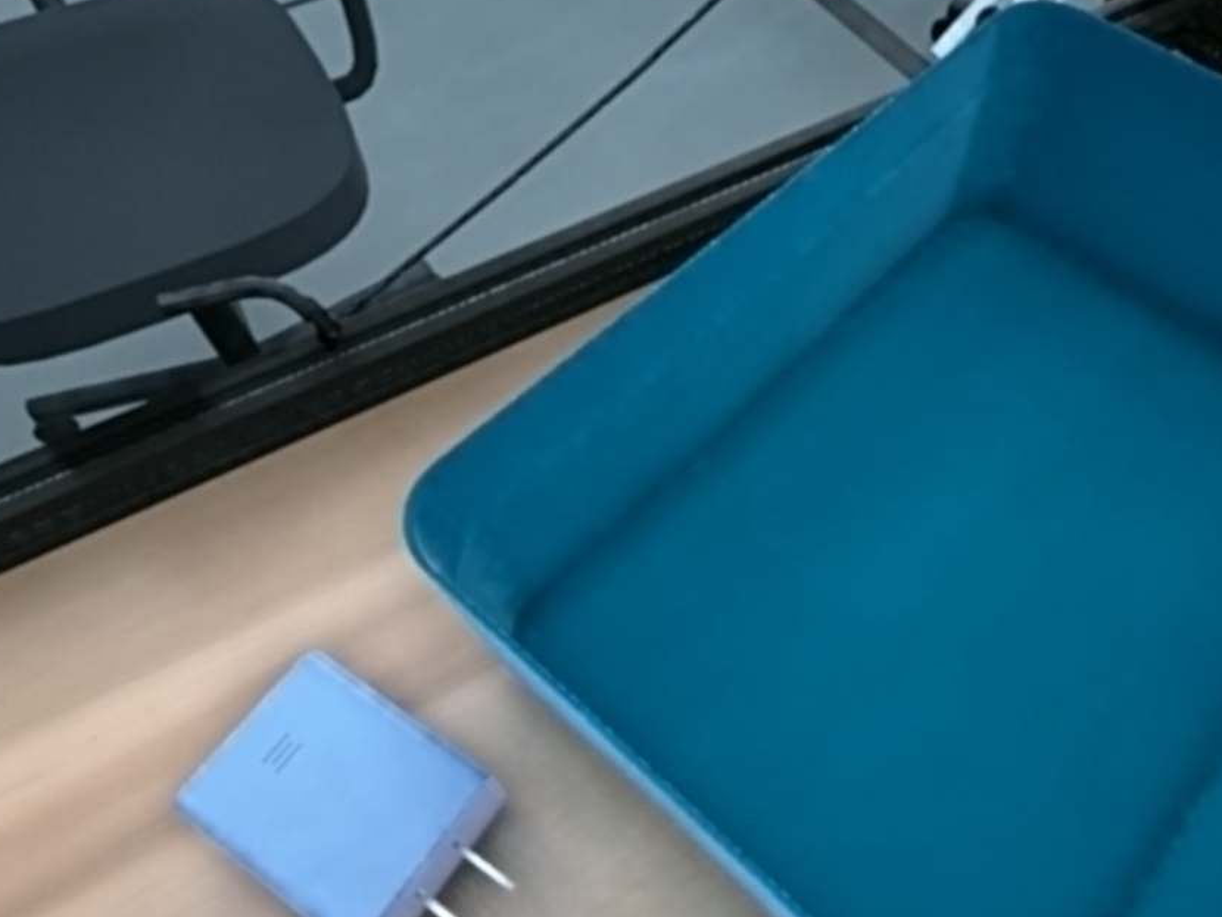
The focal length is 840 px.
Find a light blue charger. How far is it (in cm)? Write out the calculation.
Position in the image: (321, 795)
Edges: (244, 719), (444, 885)
Size in pixels = √((444 − 244)² + (885 − 719)²) = 260 px
Physical size ≈ 5.9 cm
Distance from the camera = focal length × physical size ÷ size in pixels = 840 × 5.9 ÷ 260 = 19.1 cm
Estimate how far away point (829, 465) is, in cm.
25.4
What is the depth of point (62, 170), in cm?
82.6
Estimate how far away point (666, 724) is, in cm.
21.8
